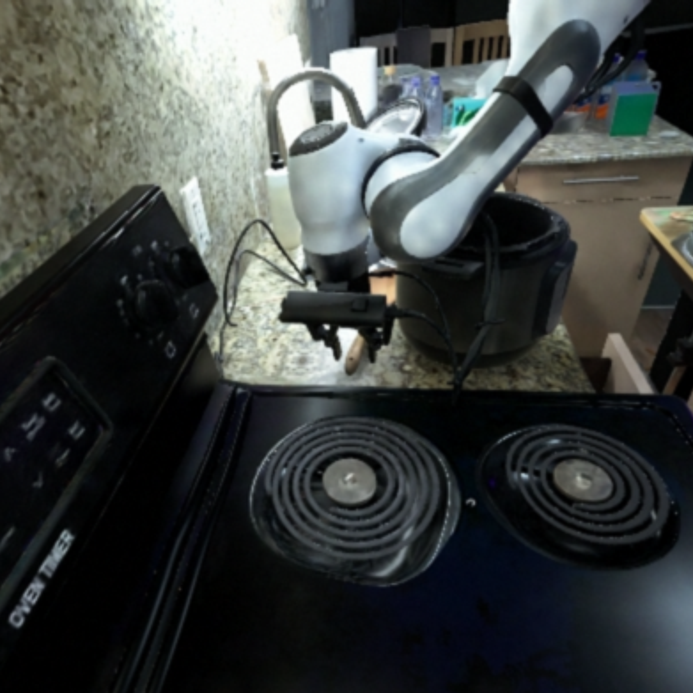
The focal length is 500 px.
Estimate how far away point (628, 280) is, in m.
1.689
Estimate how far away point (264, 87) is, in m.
1.198
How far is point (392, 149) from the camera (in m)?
0.545
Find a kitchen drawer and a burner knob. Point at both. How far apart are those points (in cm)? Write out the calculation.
Kitchen drawer: pixel (550, 188), depth ≈ 154.9 cm
Burner knob: pixel (155, 307), depth ≈ 46.5 cm
Difference across the image ≈ 103.4 cm
Depth difference = 154.9 − 46.5 = 108.4 cm
Distance = √(difference across the image² + depth difference²) = √(103.4² + 108.4²) = 149.8 cm
